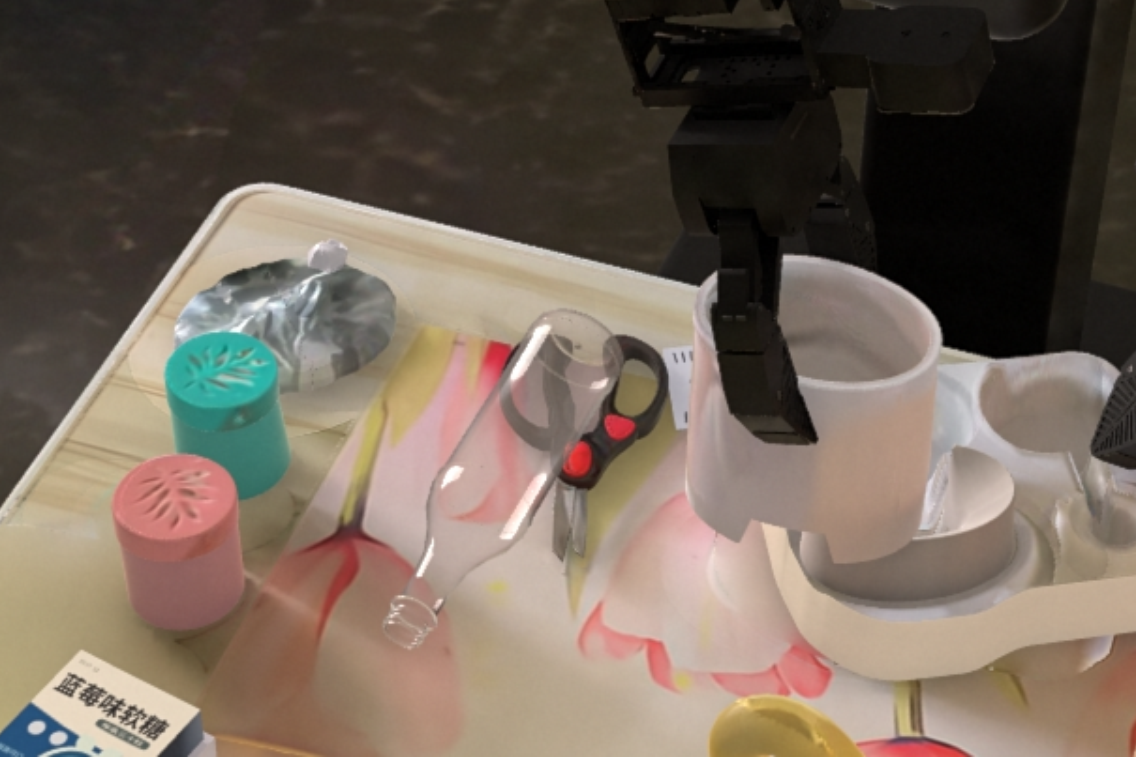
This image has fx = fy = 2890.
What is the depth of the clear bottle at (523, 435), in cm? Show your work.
Physical span ≈ 21.9 cm
Opposite edges: (394, 642), (597, 319)
Span in pixels = √((597 - 394)² + (642 - 319)²) = 381 px
Distance from the camera = focal length · physical span / span in pixels = 2890 · 21.9 / 381 = 166.1 cm
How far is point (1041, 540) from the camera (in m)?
1.594
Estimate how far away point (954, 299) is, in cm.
205.7
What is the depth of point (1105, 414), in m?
1.634
